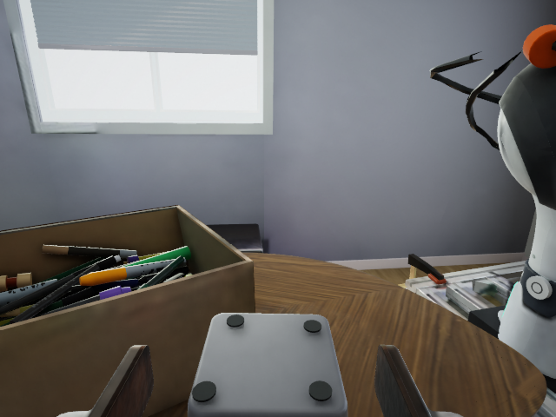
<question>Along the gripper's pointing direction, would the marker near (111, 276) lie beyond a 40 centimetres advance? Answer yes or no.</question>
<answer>No.</answer>
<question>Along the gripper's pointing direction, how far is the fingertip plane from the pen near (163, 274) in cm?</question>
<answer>19.0 centimetres.</answer>
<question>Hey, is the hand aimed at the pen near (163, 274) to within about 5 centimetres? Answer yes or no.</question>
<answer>No.</answer>
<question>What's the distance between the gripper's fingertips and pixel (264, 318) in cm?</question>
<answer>5.4 centimetres.</answer>
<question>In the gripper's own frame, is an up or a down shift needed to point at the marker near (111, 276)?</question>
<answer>Down.</answer>
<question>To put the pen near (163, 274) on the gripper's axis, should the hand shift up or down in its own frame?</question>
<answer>Down.</answer>
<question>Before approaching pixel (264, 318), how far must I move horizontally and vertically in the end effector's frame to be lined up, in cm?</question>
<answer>0.3 centimetres to the left, 2.3 centimetres down.</answer>
